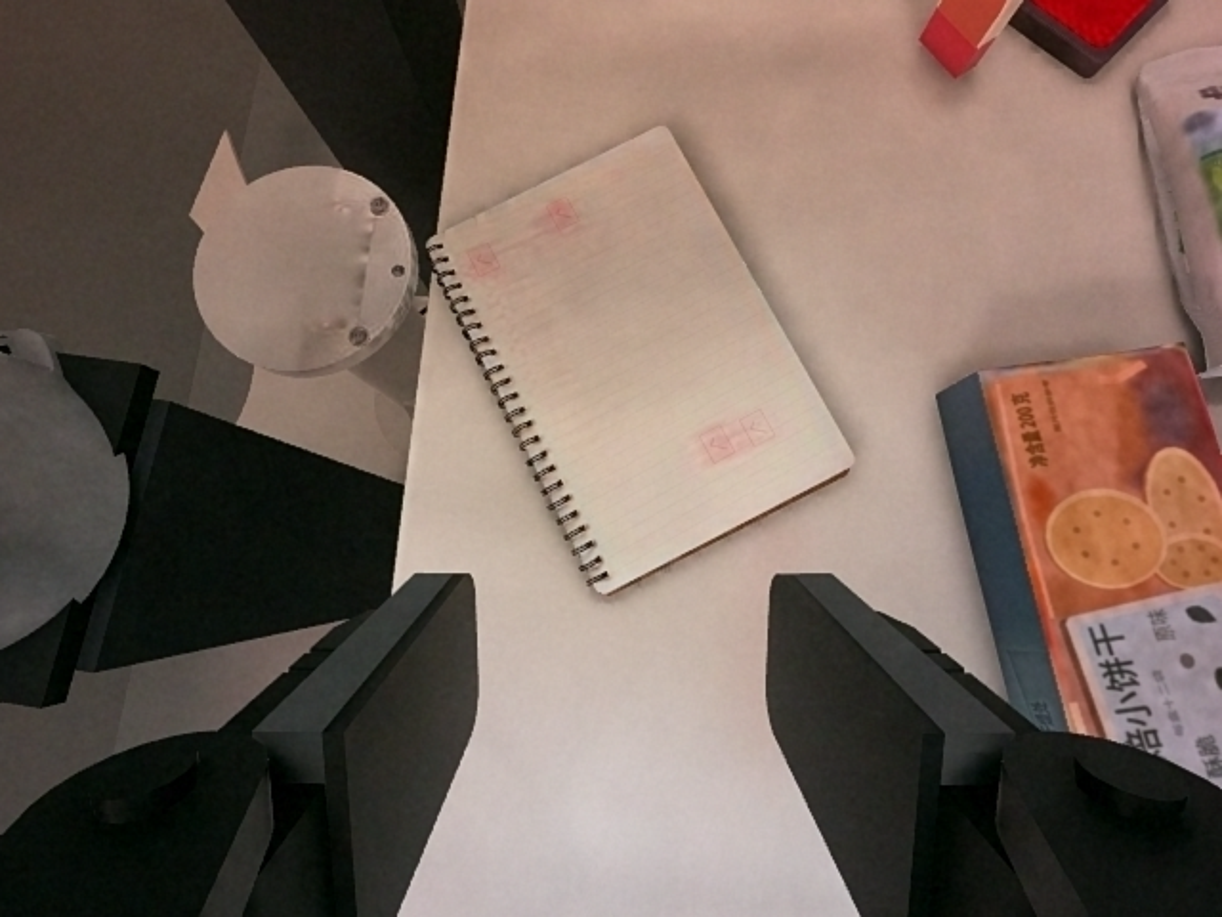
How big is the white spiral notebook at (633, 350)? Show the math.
Actual size ≈ 21.1 cm
Edges: (547, 181), (727, 534)
Size in pixels = sqrt((727 - 547)^2 + (534 - 181)^2) = 396 px
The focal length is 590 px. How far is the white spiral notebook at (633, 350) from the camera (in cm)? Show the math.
Depth = focal length * actual size / size in pixels = 590 * 21.1 / 396 = 31.4 cm
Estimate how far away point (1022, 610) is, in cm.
26.0
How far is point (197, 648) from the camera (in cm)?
36.1
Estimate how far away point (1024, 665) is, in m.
0.264
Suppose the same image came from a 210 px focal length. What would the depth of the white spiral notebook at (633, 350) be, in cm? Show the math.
Depth = focal length * actual size / size in pixels = 210 * 21.1 / 396 = 11.2 cm
